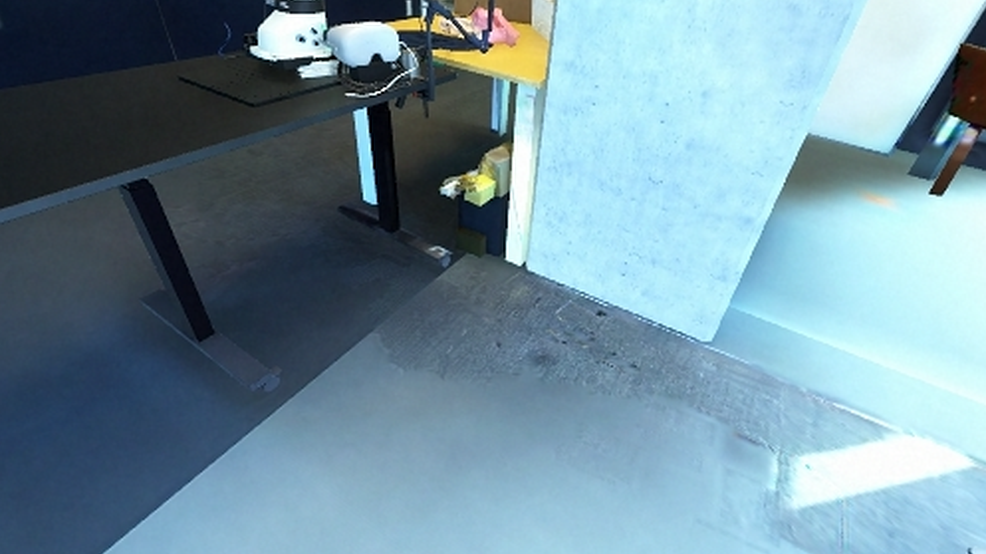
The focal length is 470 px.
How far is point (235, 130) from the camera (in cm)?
103.7
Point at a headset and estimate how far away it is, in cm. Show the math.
Location: (371, 44)
Endpoints: (333, 52), (400, 52)
Size in the image = 400 − 333 = 67 px
Real size ≈ 18.1 cm
Depth = focal length × real size ÷ size in the image = 470 × 18.1 ÷ 67 = 127.0 cm
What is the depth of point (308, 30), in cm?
130.3
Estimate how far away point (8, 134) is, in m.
0.922
